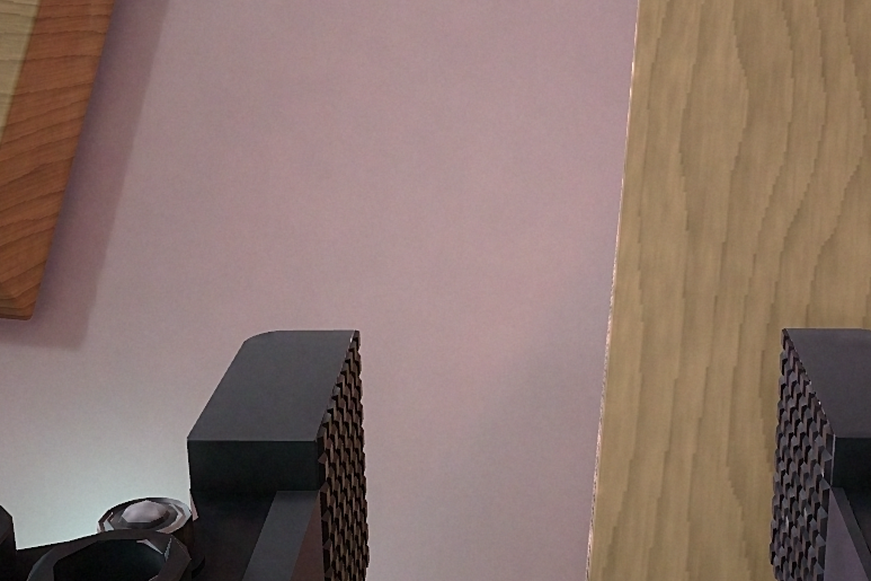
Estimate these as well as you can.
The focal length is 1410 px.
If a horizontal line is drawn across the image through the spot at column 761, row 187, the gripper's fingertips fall below it.
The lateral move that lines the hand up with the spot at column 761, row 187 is 2.2cm to the right.
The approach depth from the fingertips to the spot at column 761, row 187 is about 6.1cm.
